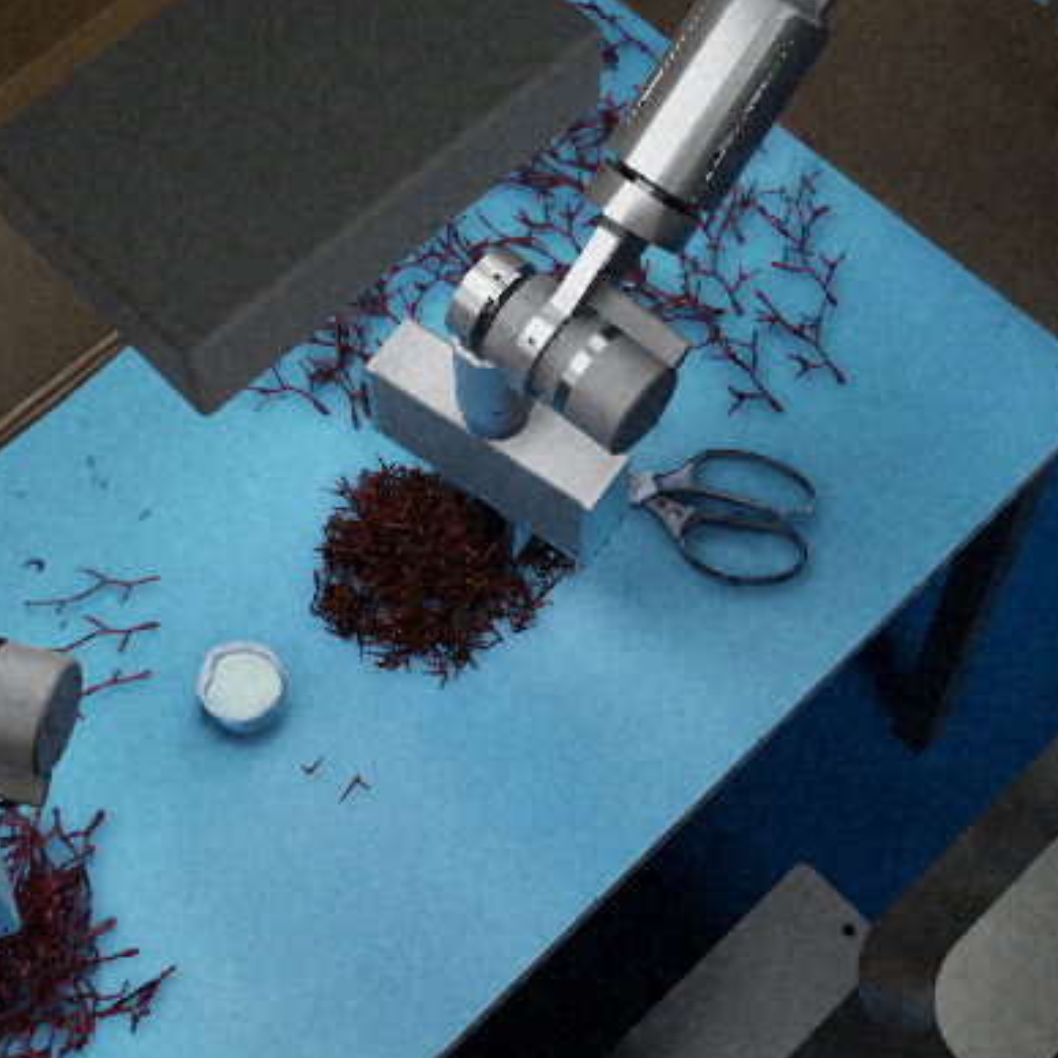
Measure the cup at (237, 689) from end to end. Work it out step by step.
Physical span ≈ 5.6 cm
Endpoints: (222, 722), (261, 643)
Span in pixels = √((261 - 222)² + (722 - 643)²) = 88 px
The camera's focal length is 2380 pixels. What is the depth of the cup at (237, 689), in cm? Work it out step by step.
Depth = focal length · physical span / span in pixels = 2380 · 5.6 / 88 = 151.5 cm
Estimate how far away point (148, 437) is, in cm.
164.1
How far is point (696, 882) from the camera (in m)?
2.212
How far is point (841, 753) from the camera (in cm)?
227.3
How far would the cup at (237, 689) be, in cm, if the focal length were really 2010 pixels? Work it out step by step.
Depth = focal length · physical span / span in pixels = 2010 · 5.6 / 88 = 127.9 cm
